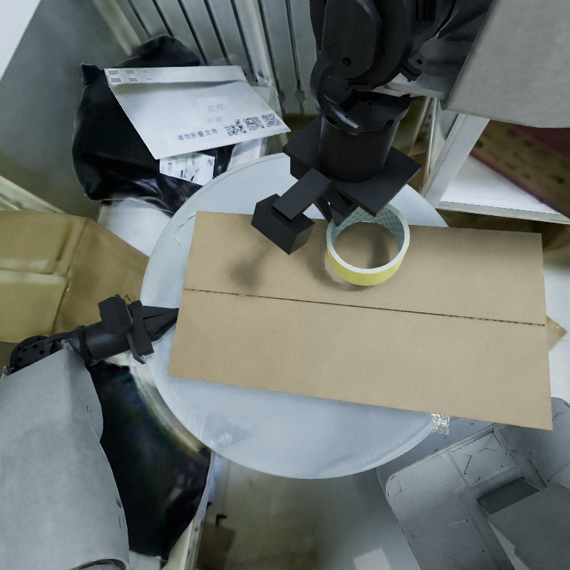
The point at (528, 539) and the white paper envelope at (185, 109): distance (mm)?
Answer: 1093
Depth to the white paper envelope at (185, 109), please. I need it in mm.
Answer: 828
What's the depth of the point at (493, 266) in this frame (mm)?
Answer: 421
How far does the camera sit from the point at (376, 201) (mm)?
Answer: 281
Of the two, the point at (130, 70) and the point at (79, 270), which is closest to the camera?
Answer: point at (79, 270)
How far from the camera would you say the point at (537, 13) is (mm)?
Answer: 156
